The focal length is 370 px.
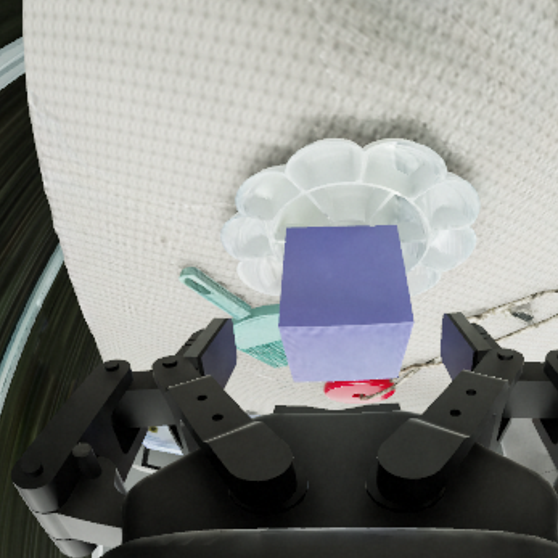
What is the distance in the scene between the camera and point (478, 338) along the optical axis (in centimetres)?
10.9

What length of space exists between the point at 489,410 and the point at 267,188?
0.18 meters

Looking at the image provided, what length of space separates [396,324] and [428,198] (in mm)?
84

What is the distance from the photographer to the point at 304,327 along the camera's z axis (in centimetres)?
18.1

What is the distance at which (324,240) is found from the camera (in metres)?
0.22

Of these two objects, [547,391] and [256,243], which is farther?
[256,243]

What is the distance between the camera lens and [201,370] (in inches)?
4.62

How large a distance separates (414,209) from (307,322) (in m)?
0.10

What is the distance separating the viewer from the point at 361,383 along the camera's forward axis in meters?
0.45

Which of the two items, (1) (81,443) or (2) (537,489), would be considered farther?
(1) (81,443)

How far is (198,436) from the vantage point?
70 mm

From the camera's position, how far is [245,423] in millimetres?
74

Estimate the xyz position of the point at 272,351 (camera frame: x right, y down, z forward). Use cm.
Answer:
(-0.8, 7.9, 40.1)

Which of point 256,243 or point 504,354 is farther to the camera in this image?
point 256,243

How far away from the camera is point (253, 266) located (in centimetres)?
27.5

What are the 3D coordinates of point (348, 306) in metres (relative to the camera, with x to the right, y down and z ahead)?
(0.035, 0.014, 0.185)
